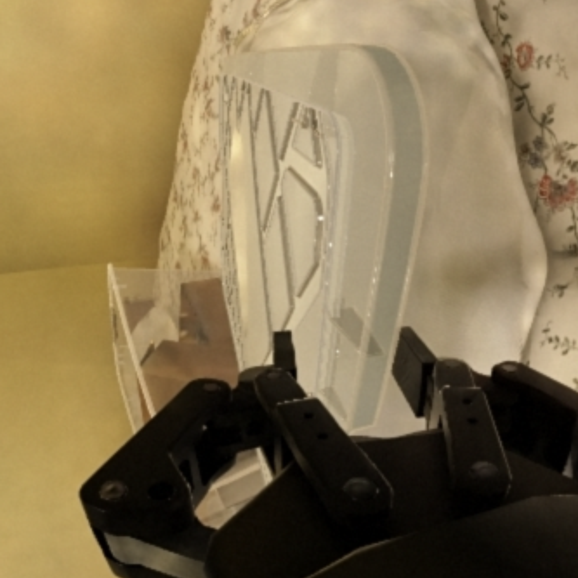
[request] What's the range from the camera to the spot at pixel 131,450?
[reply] 8.8 cm.
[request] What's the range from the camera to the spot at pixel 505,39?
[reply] 29.4 cm.
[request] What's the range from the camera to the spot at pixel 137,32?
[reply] 97.4 cm.
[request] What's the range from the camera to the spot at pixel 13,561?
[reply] 107.5 cm.
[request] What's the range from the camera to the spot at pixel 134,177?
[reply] 147.5 cm.
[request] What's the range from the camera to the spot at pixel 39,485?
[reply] 127.1 cm.
